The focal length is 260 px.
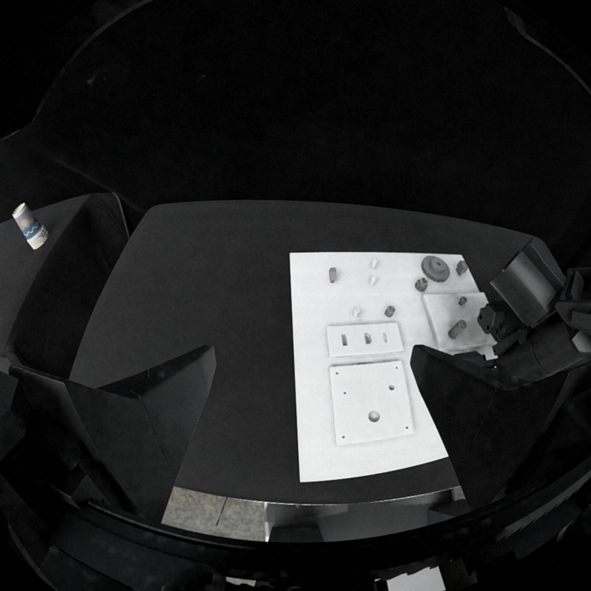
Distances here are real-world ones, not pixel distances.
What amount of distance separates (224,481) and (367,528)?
2.083 feet

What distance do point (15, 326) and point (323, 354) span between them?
2.468 feet

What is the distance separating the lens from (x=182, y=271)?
47.2 centimetres

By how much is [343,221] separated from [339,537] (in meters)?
0.897

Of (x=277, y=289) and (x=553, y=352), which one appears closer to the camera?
(x=553, y=352)

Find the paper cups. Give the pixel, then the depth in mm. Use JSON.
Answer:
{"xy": [32, 234], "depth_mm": 495}

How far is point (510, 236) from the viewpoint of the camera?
22.41 inches

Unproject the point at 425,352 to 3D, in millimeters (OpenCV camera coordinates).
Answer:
(51, 23, 94)

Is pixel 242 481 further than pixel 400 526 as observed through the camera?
No

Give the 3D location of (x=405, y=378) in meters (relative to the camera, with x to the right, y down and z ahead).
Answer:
(0.164, 0.123, 0.354)

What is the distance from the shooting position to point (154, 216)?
1.879 feet

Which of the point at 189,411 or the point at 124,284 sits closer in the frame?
the point at 189,411

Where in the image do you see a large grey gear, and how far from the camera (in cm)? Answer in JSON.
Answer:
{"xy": [434, 271], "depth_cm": 45.7}

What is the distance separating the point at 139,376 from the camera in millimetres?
67

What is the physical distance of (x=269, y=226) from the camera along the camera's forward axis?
54.2 centimetres

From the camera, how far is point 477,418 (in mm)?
61

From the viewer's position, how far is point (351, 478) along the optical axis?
0.281 meters

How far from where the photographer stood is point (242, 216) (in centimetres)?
56.2

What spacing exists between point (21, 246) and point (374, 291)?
1.125m
